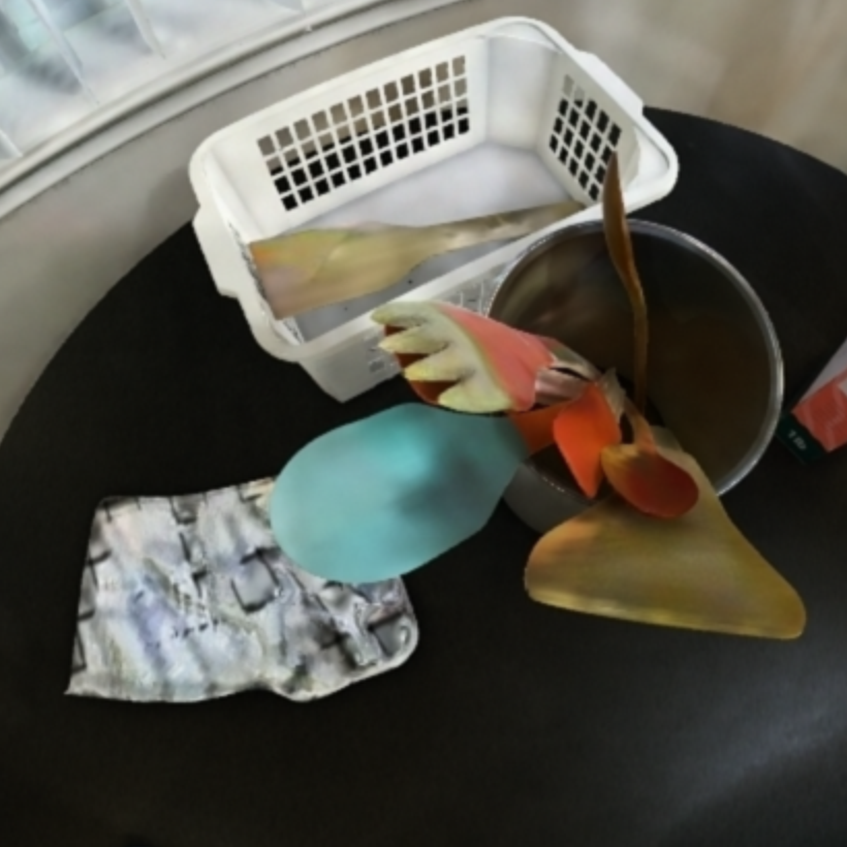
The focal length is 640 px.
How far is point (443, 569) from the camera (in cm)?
39.7
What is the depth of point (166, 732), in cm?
37.3
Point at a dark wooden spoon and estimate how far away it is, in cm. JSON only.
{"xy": [618, 257], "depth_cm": 26.6}
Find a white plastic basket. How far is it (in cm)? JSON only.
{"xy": [525, 87], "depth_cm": 44.9}
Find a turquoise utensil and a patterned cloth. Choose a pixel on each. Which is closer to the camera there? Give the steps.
Turquoise utensil: at (412, 455), depth: about 21.5 cm
Patterned cloth: at (166, 581), depth: about 39.9 cm
Compare the depths: 21.5 < 39.9
Closer to the camera: turquoise utensil
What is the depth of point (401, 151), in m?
0.52
